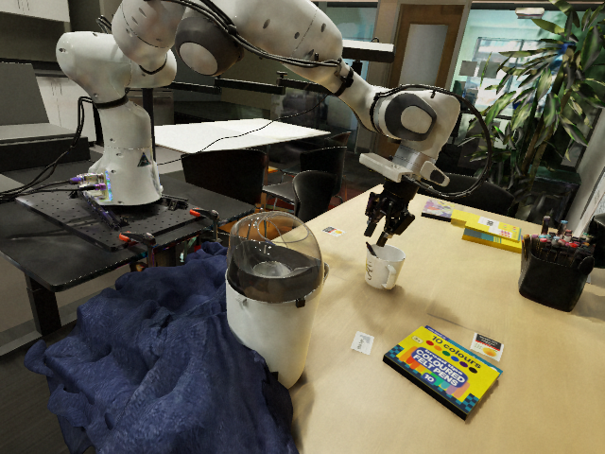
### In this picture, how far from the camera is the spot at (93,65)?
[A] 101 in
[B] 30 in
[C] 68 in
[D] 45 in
B

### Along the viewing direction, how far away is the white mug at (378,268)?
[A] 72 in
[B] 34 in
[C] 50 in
B

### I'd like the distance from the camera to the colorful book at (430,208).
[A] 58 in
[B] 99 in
A

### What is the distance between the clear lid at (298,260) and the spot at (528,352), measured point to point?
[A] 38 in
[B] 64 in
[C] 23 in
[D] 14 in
C

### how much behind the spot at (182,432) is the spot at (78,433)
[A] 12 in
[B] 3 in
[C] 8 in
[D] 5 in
B

